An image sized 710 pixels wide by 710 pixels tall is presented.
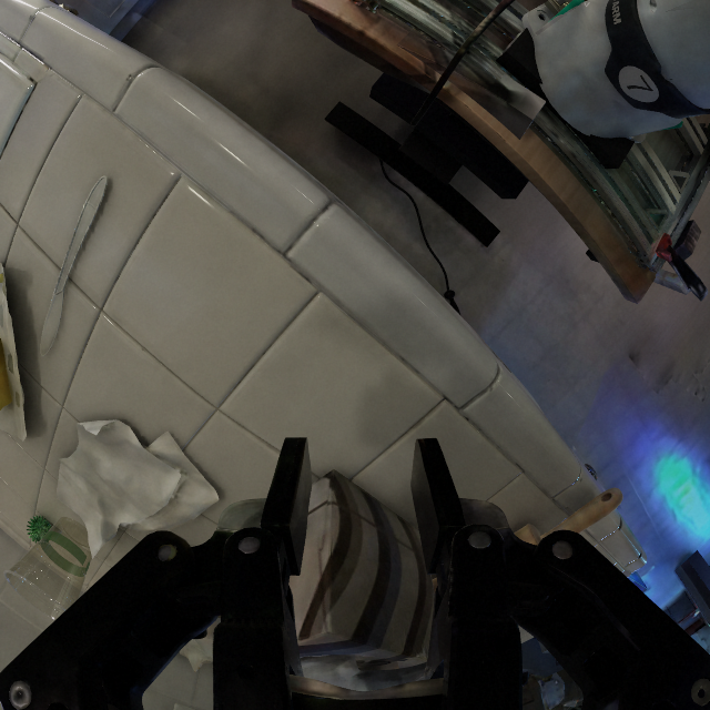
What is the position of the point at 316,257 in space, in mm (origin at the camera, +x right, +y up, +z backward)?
(-22, 55, -198)

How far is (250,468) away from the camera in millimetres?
256

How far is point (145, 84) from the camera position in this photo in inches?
5.76

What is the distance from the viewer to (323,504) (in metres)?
0.23

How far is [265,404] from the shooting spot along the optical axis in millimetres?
234

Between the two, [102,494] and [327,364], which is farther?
[102,494]

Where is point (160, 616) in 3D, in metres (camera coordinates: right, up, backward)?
(-0.046, -0.062, -0.060)

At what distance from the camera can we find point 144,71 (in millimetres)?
144

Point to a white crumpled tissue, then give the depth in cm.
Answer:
(115, 457), 24.5 cm

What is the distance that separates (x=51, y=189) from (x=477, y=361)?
32.2 cm

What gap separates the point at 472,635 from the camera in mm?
43

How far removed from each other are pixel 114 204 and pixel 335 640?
0.28 metres

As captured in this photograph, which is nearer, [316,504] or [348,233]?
[348,233]

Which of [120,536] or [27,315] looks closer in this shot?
[27,315]

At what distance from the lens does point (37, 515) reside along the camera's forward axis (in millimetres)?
295

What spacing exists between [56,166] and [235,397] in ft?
0.71

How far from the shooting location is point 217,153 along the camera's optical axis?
169mm

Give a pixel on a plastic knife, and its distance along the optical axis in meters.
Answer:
(49,337), 0.207 meters

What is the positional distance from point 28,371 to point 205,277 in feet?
0.68
